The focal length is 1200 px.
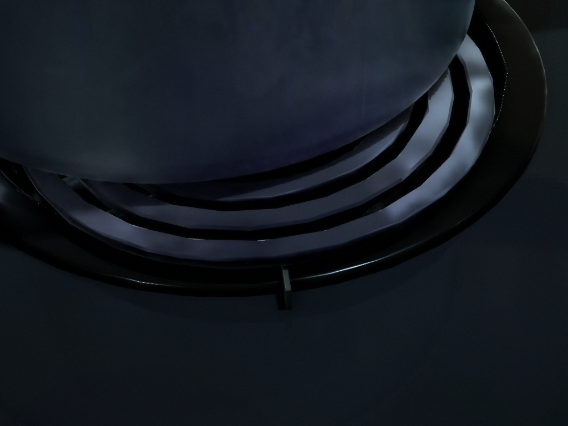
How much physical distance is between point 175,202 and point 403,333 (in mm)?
82

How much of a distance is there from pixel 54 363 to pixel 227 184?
0.068m

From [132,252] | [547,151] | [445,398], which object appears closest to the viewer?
[445,398]

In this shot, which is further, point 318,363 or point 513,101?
point 513,101

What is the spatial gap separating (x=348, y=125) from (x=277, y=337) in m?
0.061

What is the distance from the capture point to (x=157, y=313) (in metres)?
0.305

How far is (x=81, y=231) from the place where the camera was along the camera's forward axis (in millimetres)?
322

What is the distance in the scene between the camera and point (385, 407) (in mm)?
282

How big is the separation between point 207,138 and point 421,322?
0.071 meters

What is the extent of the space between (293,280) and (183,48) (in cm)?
6.7

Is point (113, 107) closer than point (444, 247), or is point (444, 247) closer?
point (113, 107)

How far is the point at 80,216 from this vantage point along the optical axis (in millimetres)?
315

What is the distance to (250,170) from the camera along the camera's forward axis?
31.6 cm

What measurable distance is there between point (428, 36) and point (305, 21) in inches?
1.90

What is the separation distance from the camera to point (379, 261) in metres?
0.313

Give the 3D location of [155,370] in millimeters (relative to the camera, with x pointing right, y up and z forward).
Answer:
(-31, -38, 291)

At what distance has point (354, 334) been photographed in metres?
0.299

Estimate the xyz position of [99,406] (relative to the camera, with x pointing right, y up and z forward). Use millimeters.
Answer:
(-44, -46, 283)

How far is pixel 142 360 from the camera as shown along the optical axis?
0.964ft

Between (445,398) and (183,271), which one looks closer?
(445,398)

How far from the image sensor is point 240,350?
0.970ft

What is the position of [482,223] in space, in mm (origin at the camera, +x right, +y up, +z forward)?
(54, -3, 328)

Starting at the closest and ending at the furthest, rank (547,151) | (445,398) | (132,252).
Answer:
(445,398)
(132,252)
(547,151)
